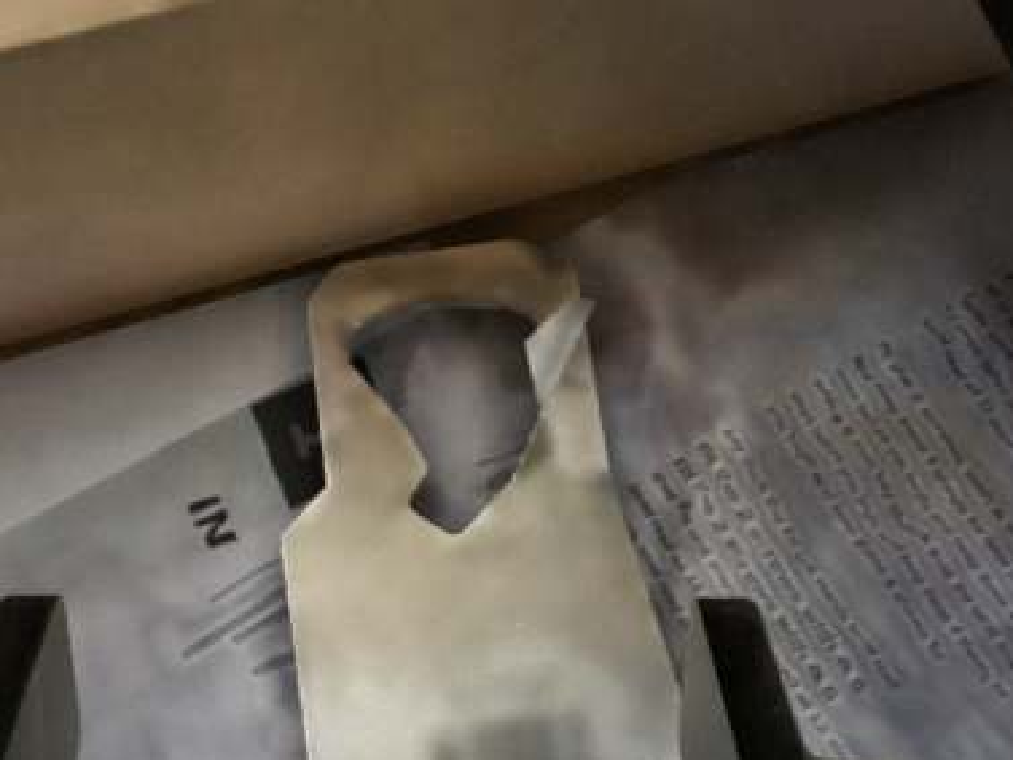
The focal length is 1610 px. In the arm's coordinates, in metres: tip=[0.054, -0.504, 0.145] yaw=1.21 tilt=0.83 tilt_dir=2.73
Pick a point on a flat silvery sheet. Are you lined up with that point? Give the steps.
Flat silvery sheet: pixel (433, 737)
Spot straight below the gripper: (363, 708)
Offset right in the picture: about 0.010 m
Offset up in the picture: about -0.005 m
Picture right, in the arm's axes = (cos(yaw), sin(yaw)) = (cos(1.21), sin(1.21)) = (0.353, 0.936)
Picture up, in the arm's axes = (-sin(yaw), cos(yaw)) = (-0.936, 0.353)
Move = offset right * picture right + offset up * picture up = 0.010 * (0.353, 0.936) + (-0.005) * (-0.936, 0.353) = (0.008, 0.008) m
Target = tip + move = (0.054, -0.504) + (0.008, 0.008) = (0.062, -0.496) m
Distance to move = sqrt(0.008^2 + 0.008^2) = 0.011 m
Lined up (within 0.02 m)? 0.011 < 0.02, so yes
